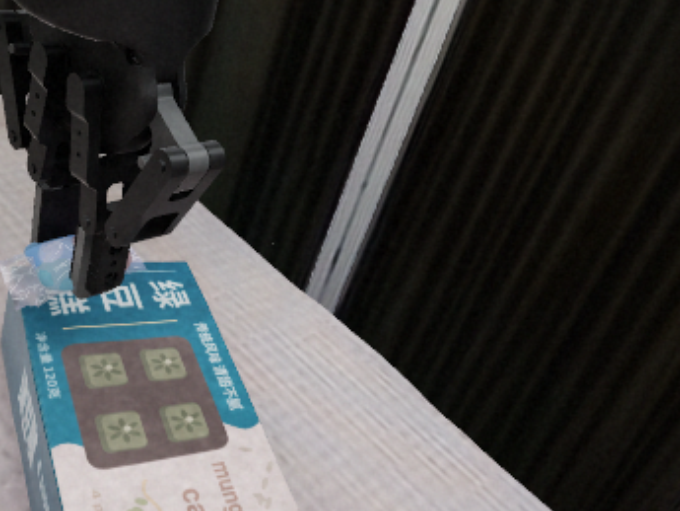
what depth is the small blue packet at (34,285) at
approx. 13.5 inches
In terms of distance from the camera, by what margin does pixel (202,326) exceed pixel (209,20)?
approx. 5.0 inches
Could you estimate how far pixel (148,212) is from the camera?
approx. 11.5 inches
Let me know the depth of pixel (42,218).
approx. 13.8 inches
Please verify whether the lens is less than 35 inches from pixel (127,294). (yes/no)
yes
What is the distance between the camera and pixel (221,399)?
approx. 15.0 inches
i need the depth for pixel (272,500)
approx. 13.4 inches
